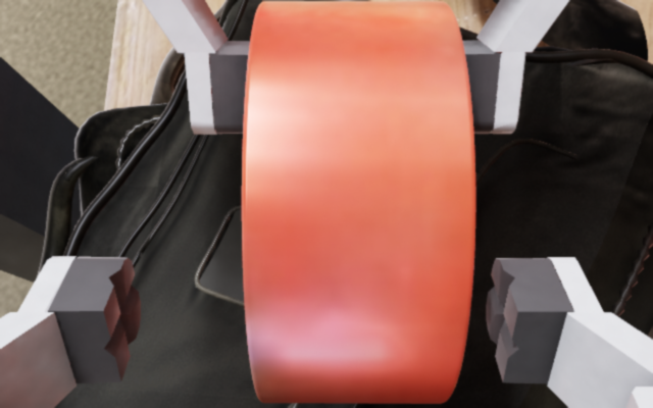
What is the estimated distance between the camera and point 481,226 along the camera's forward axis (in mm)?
288

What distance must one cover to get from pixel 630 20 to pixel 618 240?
0.662ft

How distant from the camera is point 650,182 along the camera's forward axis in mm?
301

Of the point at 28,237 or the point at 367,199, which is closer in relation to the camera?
the point at 367,199

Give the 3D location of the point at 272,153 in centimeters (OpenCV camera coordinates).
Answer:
(-0.9, -0.9, 11.3)

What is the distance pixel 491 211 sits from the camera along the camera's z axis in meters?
0.29

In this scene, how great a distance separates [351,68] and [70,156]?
0.69 m

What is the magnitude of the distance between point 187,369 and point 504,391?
129 millimetres

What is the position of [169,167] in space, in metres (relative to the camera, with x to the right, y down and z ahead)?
(-0.076, -0.018, 0.324)

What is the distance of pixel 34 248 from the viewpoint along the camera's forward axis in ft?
2.40

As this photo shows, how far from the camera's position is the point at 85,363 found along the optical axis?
11.9 centimetres

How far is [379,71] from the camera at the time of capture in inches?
4.67

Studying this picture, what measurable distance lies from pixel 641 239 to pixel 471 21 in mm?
234

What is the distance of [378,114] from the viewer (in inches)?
4.53

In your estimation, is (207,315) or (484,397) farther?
(207,315)

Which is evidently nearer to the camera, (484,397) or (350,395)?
(350,395)

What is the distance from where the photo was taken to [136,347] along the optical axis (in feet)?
0.92

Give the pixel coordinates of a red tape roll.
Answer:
(386,316)
